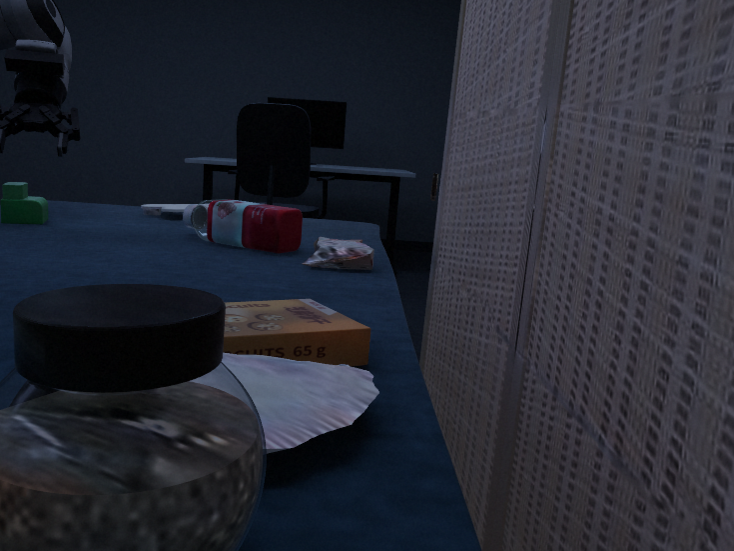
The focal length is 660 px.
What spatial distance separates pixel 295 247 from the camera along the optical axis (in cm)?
92.3

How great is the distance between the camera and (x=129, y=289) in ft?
0.746

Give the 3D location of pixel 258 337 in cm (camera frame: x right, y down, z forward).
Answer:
(-7.1, 4.0, 42.3)

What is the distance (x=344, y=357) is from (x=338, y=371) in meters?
0.083

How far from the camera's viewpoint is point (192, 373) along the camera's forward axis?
7.65 inches

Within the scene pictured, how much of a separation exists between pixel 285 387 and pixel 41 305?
0.164 metres

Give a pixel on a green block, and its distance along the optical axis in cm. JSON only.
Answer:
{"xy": [16, 192], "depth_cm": 97.8}

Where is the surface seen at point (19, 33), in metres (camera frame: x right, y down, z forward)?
(-0.601, -0.418, 1.106)

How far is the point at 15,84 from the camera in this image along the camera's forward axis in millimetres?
1124

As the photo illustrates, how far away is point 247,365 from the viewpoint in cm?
36.4

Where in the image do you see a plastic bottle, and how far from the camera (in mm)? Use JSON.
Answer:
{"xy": [221, 226], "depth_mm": 930}

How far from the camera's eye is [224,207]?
925 millimetres

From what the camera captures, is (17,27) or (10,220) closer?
(10,220)

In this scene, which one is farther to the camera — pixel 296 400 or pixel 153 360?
pixel 296 400

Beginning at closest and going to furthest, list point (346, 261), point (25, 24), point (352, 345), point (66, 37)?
point (352, 345) < point (346, 261) < point (25, 24) < point (66, 37)

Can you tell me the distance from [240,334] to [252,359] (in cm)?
5.0

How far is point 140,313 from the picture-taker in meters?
0.194

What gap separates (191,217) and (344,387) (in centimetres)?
68.3

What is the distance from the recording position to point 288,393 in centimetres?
33.8
